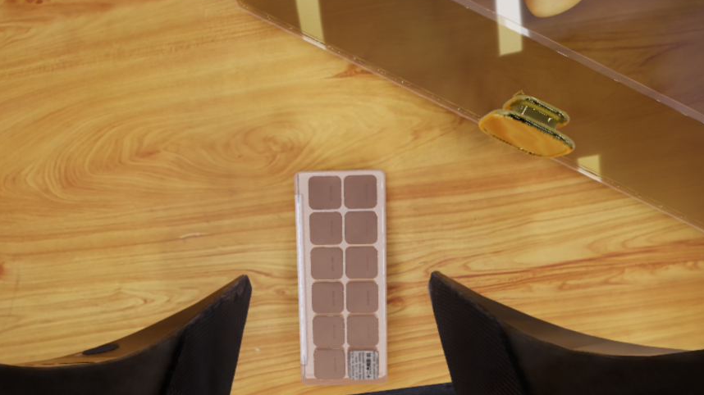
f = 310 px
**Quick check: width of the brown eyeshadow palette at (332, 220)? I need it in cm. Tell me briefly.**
The true width of the brown eyeshadow palette at (332, 220) is 5 cm.

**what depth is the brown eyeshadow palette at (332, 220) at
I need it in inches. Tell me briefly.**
The distance from the camera to the brown eyeshadow palette at (332, 220) is 7 in.

